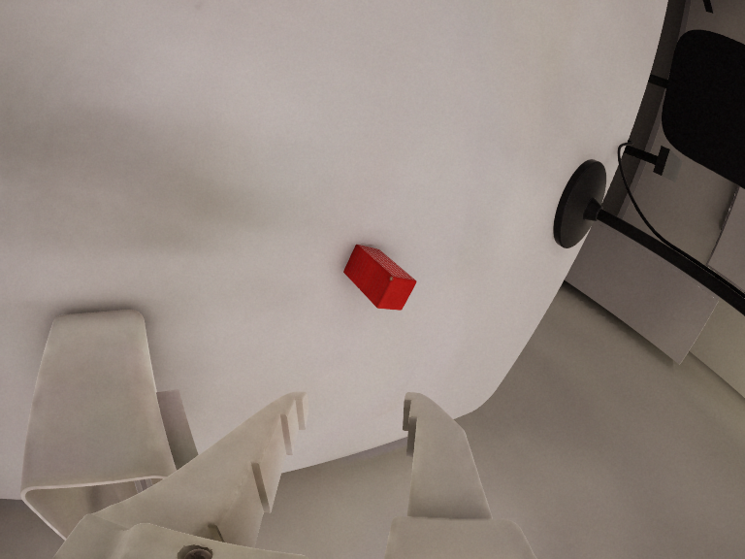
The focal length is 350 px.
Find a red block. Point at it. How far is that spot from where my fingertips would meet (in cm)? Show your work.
Where the fingertips would meet: at (354, 399), depth ~ 10.2 cm
Red block: at (365, 273), depth ~ 20.2 cm
Ahead = object depth - fingertip depth = 20.2 - 10.2 = 10.0 cm
Right of the fingertips ~ 0.1 cm
Down from the fingertips ~ -4.0 cm
Total distance = sqrt(ahead**2 + right**2 + down**2) = sqrt(10.0**2 + 0.1**2 + (-4.0)**2) = 10.8 cm
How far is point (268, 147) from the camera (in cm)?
15.3
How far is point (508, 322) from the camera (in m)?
0.402
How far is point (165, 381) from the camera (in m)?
0.186
